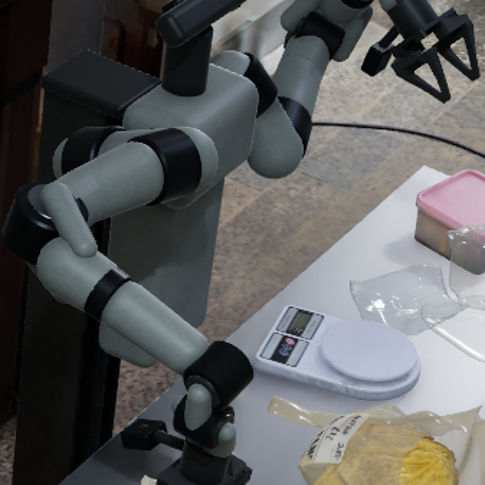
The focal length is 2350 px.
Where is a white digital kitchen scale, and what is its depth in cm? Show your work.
Pixel: (323, 363)
Endpoints: (267, 336), (420, 374)
Span in the image = sqrt((420 - 267)**2 + (374 - 336)**2) = 158 px
Physical span ~ 22.6 cm
Distance from the camera = focal length * physical span / span in the image = 2350 * 22.6 / 158 = 336.1 cm
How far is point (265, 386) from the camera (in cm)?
330.6
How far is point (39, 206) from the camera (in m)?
2.726
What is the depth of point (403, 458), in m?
3.099
